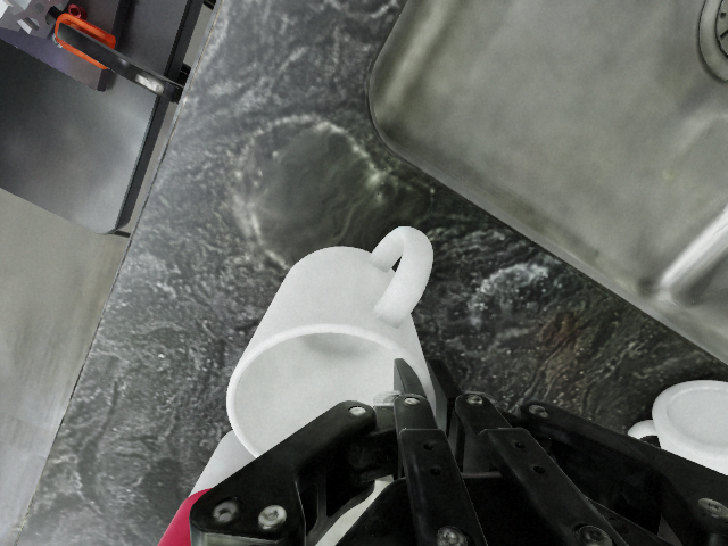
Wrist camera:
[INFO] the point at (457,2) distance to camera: 13 in
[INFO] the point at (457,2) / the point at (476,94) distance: 3 in
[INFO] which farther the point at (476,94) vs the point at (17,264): the point at (17,264)
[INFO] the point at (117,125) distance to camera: 13 in
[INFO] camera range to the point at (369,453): 5 in
